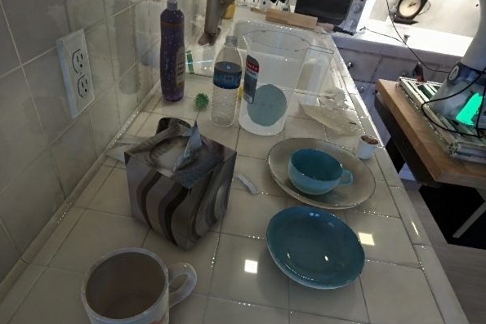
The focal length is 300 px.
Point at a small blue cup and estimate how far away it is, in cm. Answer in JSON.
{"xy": [315, 177], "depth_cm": 61.9}
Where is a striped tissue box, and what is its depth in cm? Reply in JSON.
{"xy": [199, 179], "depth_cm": 38.5}
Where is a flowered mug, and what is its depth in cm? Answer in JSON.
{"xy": [113, 304], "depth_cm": 28.7}
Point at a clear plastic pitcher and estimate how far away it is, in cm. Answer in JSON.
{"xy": [269, 86], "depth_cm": 64.8}
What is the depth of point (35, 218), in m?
0.418
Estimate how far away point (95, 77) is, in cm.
50.9
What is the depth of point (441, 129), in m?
0.852
